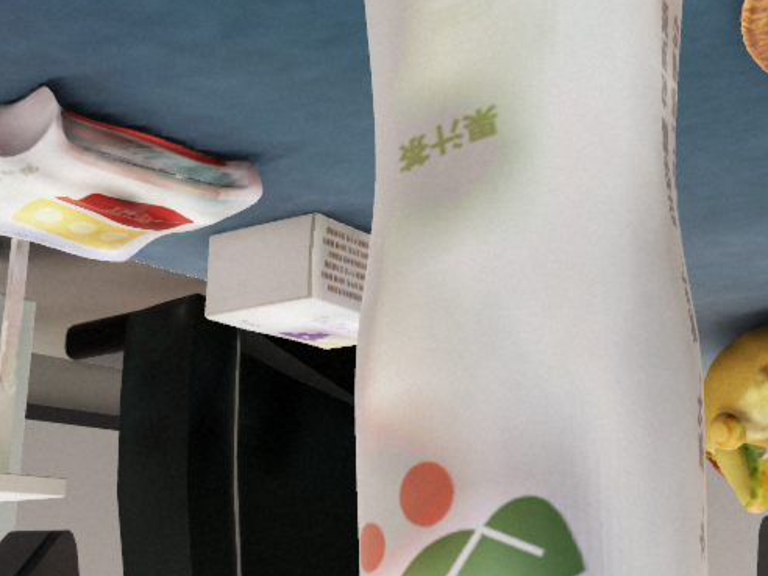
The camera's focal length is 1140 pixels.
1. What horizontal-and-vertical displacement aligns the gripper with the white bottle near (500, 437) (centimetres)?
right 1.2 centimetres, up 1.0 centimetres
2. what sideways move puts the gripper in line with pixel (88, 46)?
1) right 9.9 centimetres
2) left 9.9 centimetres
2) left 9.9 centimetres
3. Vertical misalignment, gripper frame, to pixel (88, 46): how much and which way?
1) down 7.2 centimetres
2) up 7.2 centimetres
2) up 7.2 centimetres
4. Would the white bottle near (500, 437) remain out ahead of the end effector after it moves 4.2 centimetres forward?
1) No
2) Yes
1) No
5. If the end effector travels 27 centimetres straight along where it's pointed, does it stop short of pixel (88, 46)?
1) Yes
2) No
2) No
